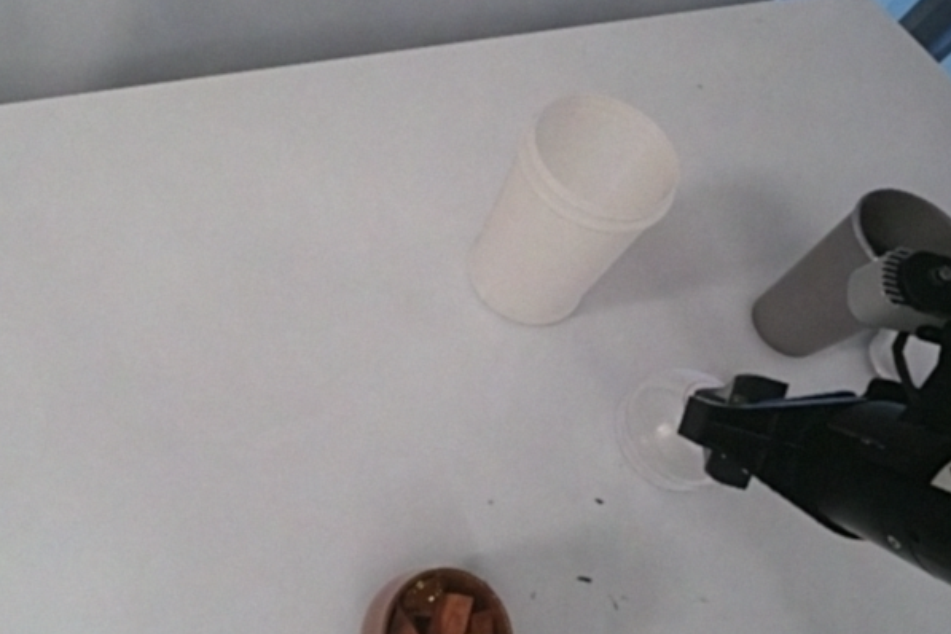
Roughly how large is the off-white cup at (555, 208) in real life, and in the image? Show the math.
Physical span ~ 16.7 cm
Edges: (476, 291), (646, 115)
Span in the image = sqrt((646 - 476)**2 + (291 - 115)**2) = 245 px
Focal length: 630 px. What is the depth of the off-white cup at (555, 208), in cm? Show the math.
Distance = focal length * physical span / span in the image = 630 * 16.7 / 245 = 42.9 cm
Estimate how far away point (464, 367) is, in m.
0.462
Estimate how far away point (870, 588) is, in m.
0.437
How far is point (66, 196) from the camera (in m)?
0.470
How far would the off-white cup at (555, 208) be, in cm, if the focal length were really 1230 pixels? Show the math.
Distance = focal length * physical span / span in the image = 1230 * 16.7 / 245 = 83.8 cm
